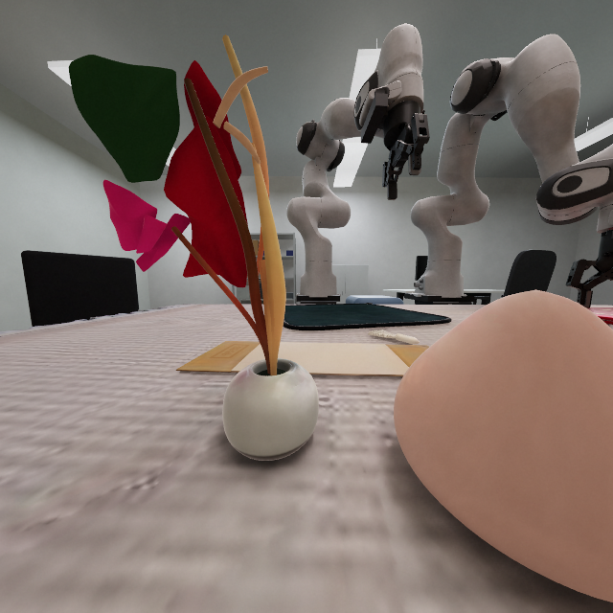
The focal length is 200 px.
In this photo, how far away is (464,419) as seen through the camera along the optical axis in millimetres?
46

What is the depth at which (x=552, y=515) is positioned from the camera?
0.04 meters

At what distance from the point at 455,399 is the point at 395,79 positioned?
633 millimetres

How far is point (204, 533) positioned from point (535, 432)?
0.260 feet

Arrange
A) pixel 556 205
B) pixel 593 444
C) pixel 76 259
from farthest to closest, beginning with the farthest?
1. pixel 76 259
2. pixel 556 205
3. pixel 593 444

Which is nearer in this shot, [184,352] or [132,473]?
[132,473]

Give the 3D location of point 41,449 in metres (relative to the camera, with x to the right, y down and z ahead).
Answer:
(-0.103, 0.056, 0.077)

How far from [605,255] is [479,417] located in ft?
2.29

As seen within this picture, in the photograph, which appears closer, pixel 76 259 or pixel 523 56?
pixel 523 56

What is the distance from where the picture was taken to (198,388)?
123mm

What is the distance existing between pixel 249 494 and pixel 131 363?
0.529ft

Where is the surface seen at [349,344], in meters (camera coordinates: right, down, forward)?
(0.044, 0.039, 0.203)

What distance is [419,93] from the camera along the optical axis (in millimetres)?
408

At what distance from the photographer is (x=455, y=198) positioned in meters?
0.72

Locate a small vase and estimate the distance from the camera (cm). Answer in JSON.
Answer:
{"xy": [267, 412], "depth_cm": 6.7}

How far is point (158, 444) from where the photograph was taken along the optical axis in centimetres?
8.0

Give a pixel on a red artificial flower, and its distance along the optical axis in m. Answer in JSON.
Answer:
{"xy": [213, 189], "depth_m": 0.071}

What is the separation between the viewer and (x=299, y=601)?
0.04m

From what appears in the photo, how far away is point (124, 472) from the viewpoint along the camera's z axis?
0.07 meters
